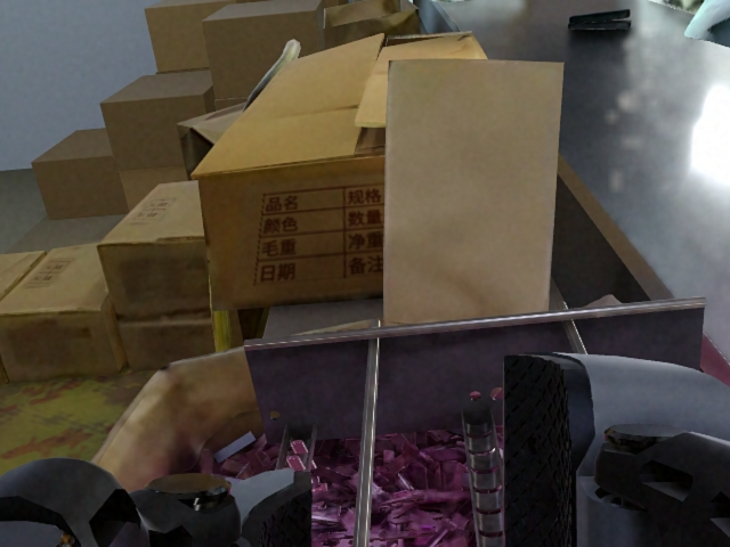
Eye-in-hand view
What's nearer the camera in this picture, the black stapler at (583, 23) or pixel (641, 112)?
pixel (641, 112)
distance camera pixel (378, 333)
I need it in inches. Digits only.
12.5
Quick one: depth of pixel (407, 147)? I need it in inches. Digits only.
17.6
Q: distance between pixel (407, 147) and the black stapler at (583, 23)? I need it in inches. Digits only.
40.2
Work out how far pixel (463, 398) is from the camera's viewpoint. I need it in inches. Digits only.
13.5
